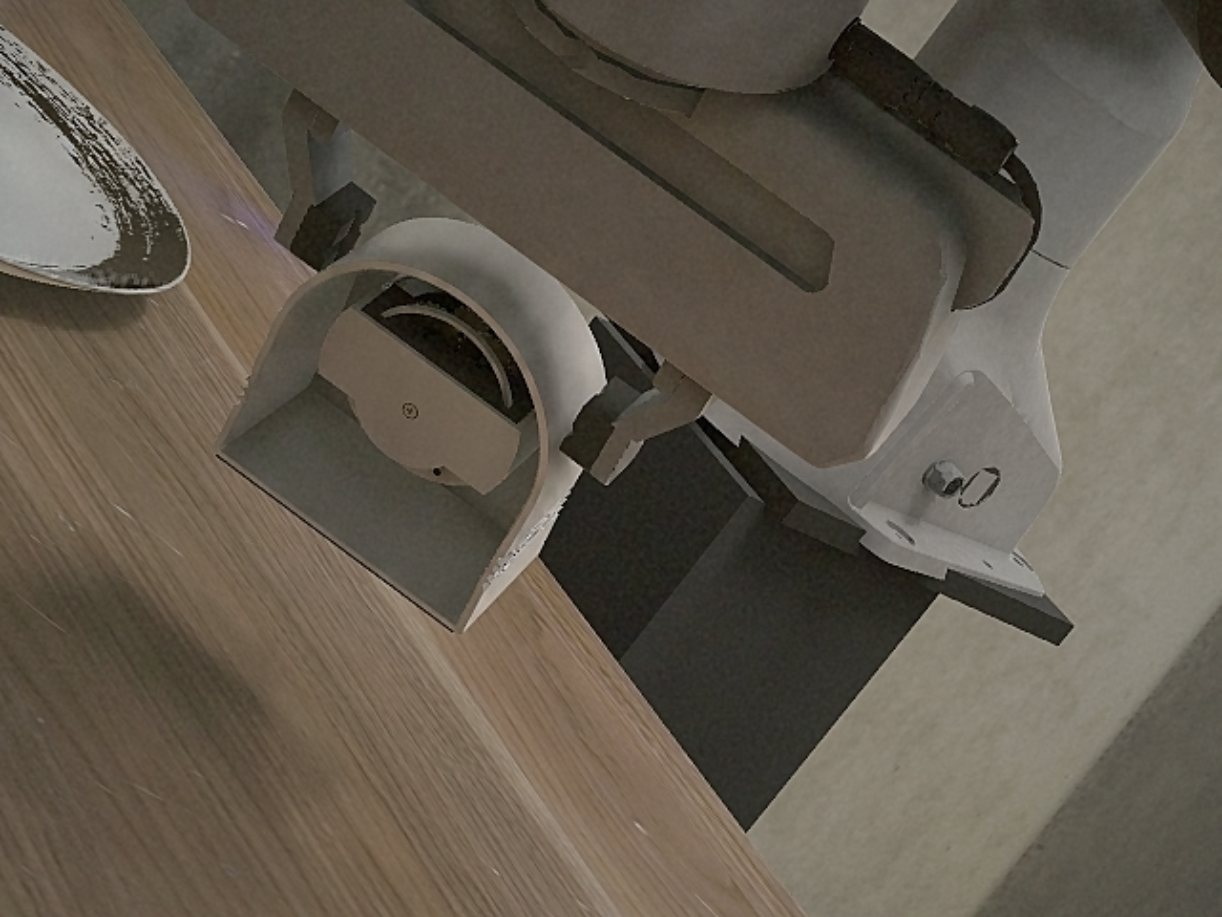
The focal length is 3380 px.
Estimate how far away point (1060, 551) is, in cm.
244.5
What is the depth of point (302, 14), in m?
0.782
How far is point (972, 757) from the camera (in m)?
2.529
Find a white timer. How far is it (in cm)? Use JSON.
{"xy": [422, 478], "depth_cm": 88.1}
